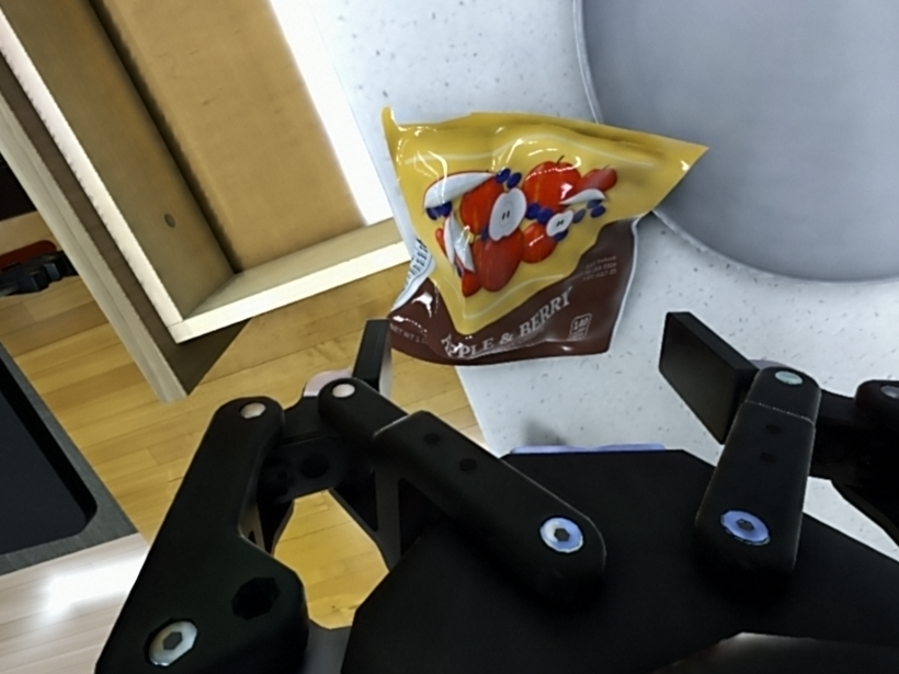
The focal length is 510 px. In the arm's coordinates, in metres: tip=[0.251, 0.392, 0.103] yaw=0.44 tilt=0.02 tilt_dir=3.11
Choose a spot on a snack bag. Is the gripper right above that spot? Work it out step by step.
Snack bag: pixel (565, 226)
Going straight down, the gripper lands at: (502, 282)
Gap right in the picture ≈ 0.026 m
Gap up in the picture ≈ 0.022 m
Picture right, in the arm's axes = (cos(yaw), sin(yaw)) = (cos(0.44), sin(0.44)) = (0.905, 0.426)
Picture up, in the arm's axes = (-sin(yaw), cos(yaw)) = (-0.426, 0.905)
Move = gap right * picture right + gap up * picture up = 0.026 * (0.905, 0.426) + 0.022 * (-0.426, 0.905) = (0.014, 0.031) m
Target = tip + move = (0.251, 0.392) + (0.014, 0.031) = (0.265, 0.423) m
Length of the move = sqrt(0.014^2 + 0.031^2) = 0.034 m
Lined up (within 0.02 m)? 0.034 >= 0.02, so no
